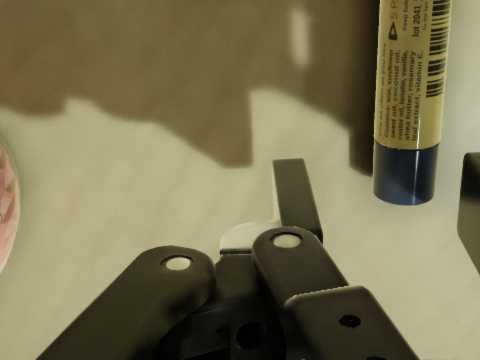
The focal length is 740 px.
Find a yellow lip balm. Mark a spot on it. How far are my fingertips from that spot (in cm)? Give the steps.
Where the fingertips would meet: pixel (380, 193), depth ~ 17.3 cm
Yellow lip balm: pixel (402, 29), depth ~ 16.4 cm
Ahead = object depth - fingertip depth = 16.4 - 17.3 = -0.9 cm
Right of the fingertips ~ 0.3 cm
Down from the fingertips ~ -3.7 cm
Straight-line distance = sqrt(ahead**2 + right**2 + down**2) = sqrt((-0.9)**2 + 0.3**2 + (-3.7)**2) = 3.8 cm
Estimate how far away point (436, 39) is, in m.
0.165
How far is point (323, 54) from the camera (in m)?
0.182
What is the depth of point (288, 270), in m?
0.117
